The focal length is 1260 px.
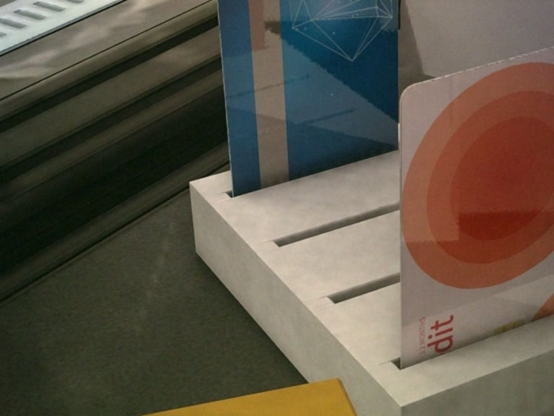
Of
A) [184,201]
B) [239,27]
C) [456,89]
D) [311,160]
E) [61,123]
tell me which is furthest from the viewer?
[61,123]

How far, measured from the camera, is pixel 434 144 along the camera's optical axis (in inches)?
10.15

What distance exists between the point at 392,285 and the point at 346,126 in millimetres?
67

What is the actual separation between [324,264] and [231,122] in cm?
5.0

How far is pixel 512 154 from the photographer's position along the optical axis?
26.9 cm

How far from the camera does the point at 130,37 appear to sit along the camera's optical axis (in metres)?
0.51

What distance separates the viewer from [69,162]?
42.4 centimetres

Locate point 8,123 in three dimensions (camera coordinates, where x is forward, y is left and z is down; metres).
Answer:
(0.464, 0.099, -0.031)

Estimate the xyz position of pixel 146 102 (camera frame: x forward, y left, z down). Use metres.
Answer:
(0.475, 0.049, -0.040)

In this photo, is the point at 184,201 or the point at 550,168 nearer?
the point at 550,168

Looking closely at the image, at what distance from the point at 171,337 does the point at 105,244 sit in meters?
0.05

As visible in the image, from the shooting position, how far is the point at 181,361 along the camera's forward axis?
0.33 metres

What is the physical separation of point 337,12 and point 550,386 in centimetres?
11.7

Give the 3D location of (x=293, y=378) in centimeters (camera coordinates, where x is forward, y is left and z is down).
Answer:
(31.8, -0.4, 4.3)

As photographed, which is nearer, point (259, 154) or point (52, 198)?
point (259, 154)

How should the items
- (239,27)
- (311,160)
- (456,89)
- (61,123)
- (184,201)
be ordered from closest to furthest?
(456,89), (239,27), (311,160), (184,201), (61,123)

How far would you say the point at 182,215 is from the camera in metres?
0.39

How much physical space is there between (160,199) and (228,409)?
0.25 meters

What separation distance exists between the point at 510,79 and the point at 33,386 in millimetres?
146

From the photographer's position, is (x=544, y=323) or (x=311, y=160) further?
(x=311, y=160)

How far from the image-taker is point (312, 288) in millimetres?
309

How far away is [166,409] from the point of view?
12.23 inches

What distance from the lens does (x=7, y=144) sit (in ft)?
1.44
